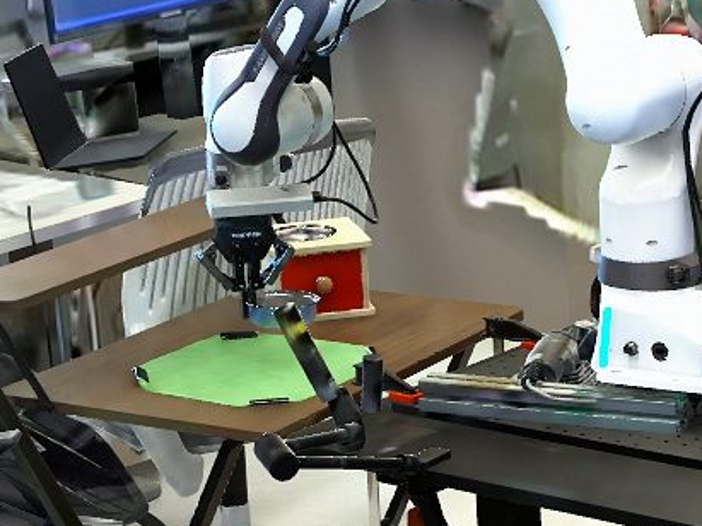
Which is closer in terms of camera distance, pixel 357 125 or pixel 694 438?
pixel 694 438

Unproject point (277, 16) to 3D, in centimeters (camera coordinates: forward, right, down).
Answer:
(326.0, -9.0, -30.2)

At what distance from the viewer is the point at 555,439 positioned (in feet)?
10.250

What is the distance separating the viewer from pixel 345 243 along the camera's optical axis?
373.1 cm

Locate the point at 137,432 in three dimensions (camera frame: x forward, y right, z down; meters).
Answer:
(4.144, -0.331, 0.264)

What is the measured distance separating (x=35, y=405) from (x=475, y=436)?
2.075ft

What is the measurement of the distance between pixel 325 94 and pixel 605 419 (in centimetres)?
58.0

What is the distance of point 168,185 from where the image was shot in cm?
402.1

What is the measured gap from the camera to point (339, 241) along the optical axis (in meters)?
3.740

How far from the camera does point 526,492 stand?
9.723ft

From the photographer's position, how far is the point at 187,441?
4.180 m

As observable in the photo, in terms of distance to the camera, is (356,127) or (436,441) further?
(356,127)

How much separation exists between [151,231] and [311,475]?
156.5 cm

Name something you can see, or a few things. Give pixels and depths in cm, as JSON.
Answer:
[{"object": "green cloth", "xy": [272, 374], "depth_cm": 349.5}]

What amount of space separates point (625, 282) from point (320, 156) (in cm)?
107.8

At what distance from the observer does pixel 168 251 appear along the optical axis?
370.9 cm

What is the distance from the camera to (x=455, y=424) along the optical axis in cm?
322.0
